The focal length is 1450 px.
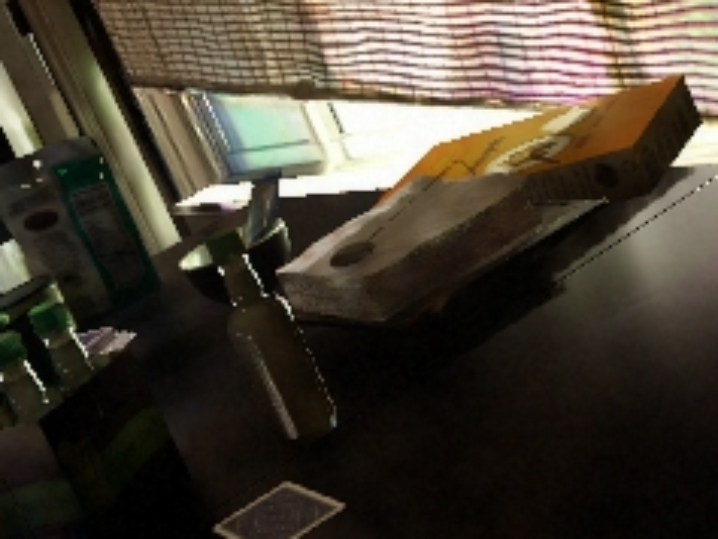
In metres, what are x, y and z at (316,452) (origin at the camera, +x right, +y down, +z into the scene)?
(-0.030, 0.131, 1.030)

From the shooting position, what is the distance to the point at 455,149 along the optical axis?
4.984 feet

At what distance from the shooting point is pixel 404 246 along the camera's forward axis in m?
1.147

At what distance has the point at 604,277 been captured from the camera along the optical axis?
3.732 ft

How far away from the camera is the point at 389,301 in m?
1.124

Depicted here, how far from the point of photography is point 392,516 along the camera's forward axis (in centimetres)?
88.2

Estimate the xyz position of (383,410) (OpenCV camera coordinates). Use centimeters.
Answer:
(1.8, 10.3, 105.7)

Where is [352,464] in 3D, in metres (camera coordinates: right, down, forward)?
(-0.004, 0.133, 0.983)

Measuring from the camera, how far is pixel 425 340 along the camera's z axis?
1.165 m

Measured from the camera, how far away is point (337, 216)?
1.708 m

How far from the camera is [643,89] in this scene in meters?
1.434

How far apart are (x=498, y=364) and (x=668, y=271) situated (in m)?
0.154

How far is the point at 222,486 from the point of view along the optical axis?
104.2 cm
